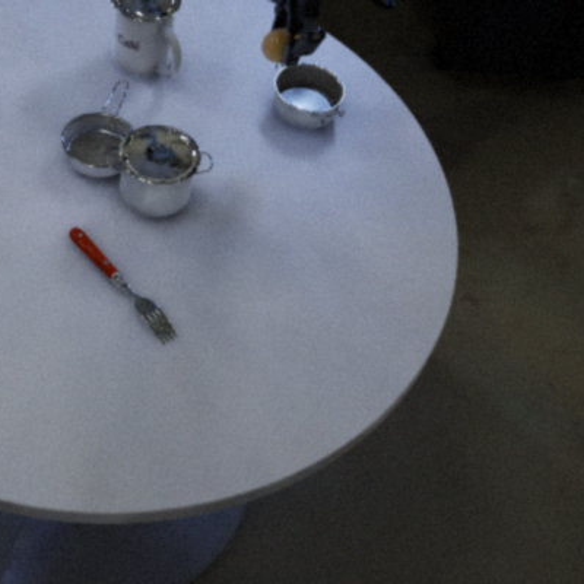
the tall steel pot at (156, 206) depth ... 132 cm.
required jaw opening for the low steel pot at (304, 85) ... 10 cm.
direct distance the pan at (88, 143)–the tall steel pot at (156, 206) ... 15 cm.
depth of the low steel pot at (304, 85) ... 151 cm.
the white mug at (142, 57) distance from the fork at (142, 305) ... 40 cm.
